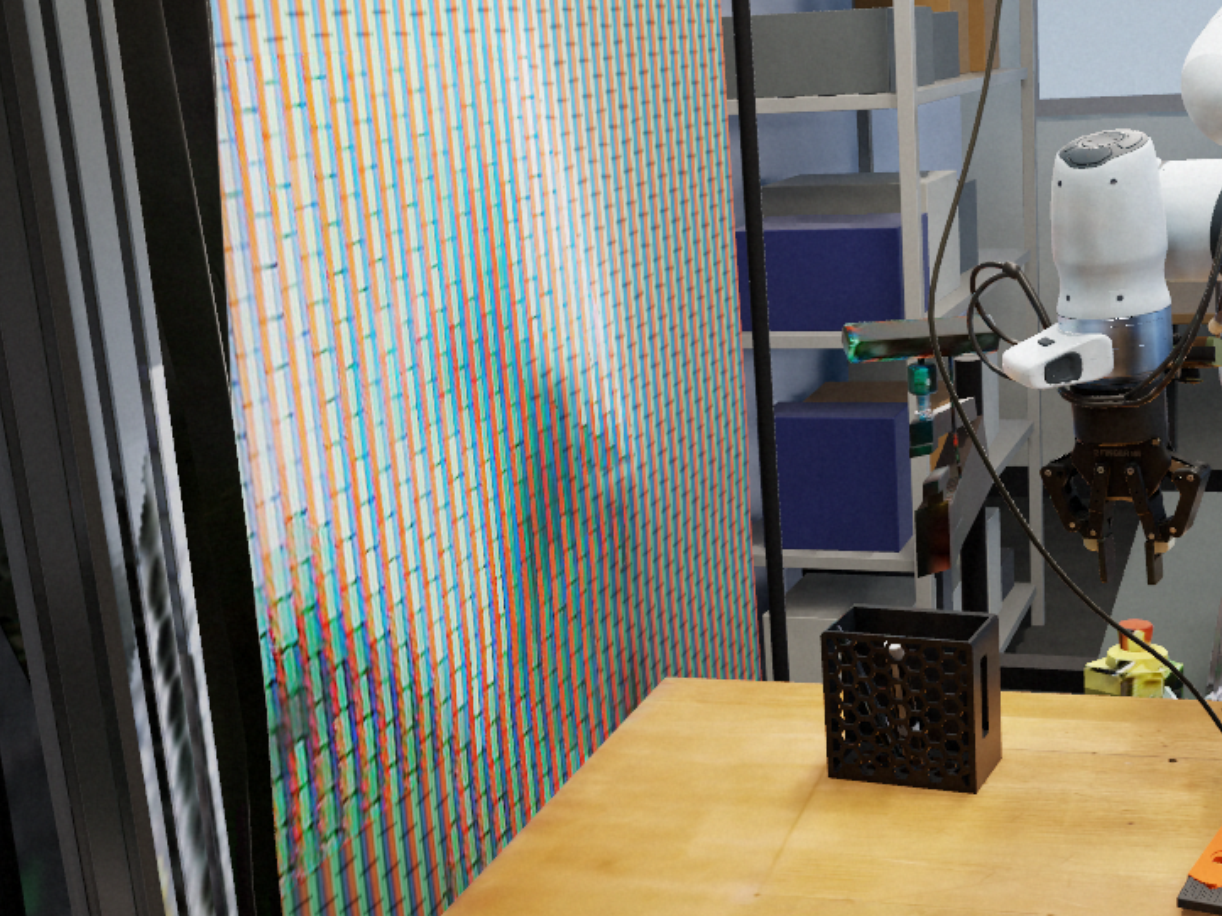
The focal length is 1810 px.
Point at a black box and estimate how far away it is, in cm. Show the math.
Location: (965, 695)
Opposite edges: (911, 606), (911, 787)
Span in the image = 787 - 606 = 181 px
Actual span ≈ 15.6 cm
Distance from the camera = focal length * actual span / span in the image = 1810 * 15.6 / 181 = 156.0 cm
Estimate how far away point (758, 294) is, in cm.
281.1
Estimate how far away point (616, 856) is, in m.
1.445
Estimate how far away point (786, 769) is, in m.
1.594
